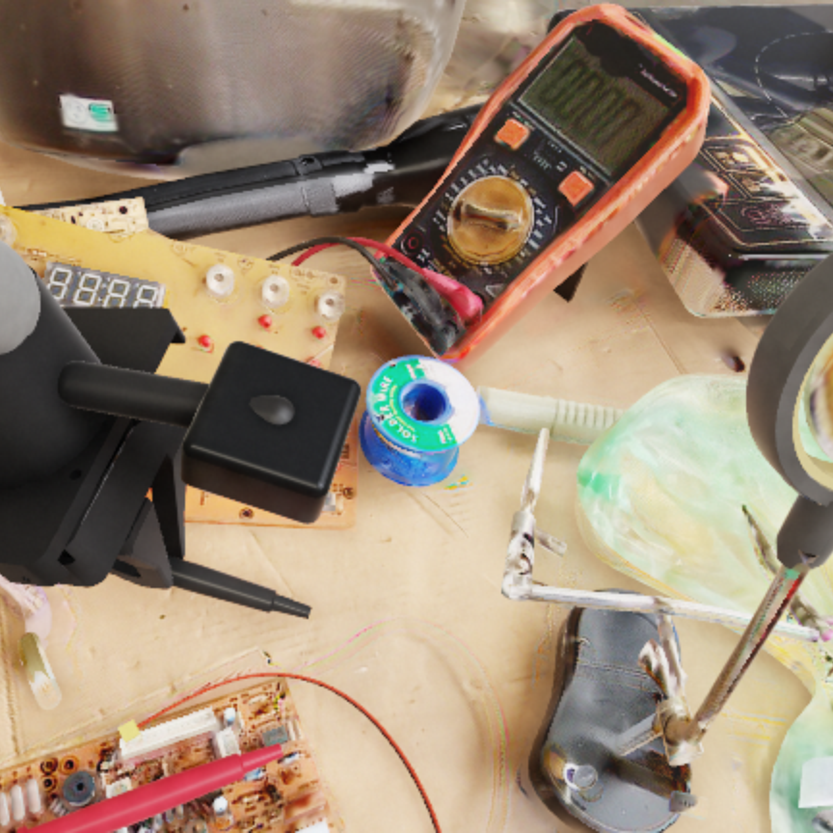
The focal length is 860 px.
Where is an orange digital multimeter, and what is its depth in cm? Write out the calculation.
Position in the image: (477, 243)
Edges: (415, 331), (666, 40)
Size in pixels = √((666 - 415)² + (331 - 40)²) = 384 px
True size ≈ 17.8 cm
Distance = focal length · true size / size in pixels = 860 · 17.8 / 384 = 39.9 cm
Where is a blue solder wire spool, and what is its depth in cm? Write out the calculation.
Position in the image: (411, 405)
Edges: (386, 478), (443, 362)
Size in pixels = √((443 - 386)² + (478 - 362)²) = 129 px
True size ≈ 6.3 cm
Distance = focal length · true size / size in pixels = 860 · 6.3 / 129 = 42.0 cm
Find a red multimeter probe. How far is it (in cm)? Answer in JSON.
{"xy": [199, 785], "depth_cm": 30.9}
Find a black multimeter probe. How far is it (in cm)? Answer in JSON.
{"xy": [203, 577], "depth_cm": 34.6}
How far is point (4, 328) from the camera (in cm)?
22.3
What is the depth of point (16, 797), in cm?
30.7
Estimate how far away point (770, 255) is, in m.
0.444
